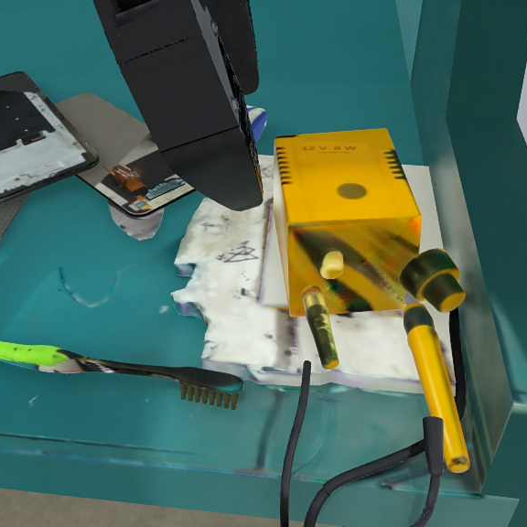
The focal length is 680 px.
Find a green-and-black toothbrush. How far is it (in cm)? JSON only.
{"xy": [187, 378], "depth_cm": 28.7}
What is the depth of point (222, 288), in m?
0.34
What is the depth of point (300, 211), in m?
0.30
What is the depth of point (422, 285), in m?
0.30
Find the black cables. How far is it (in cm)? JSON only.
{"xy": [296, 433], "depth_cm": 26.4}
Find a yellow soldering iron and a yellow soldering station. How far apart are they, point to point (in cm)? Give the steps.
Yellow soldering iron: pixel (429, 360), depth ≈ 28.0 cm
Yellow soldering station: pixel (340, 263), depth ≈ 29.5 cm
Difference across the image ≈ 5.2 cm
Depth difference = 29.5 - 28.0 = 1.5 cm
Total distance = √(difference across the image² + depth difference²) = √(5.2² + 1.5²) = 5.4 cm
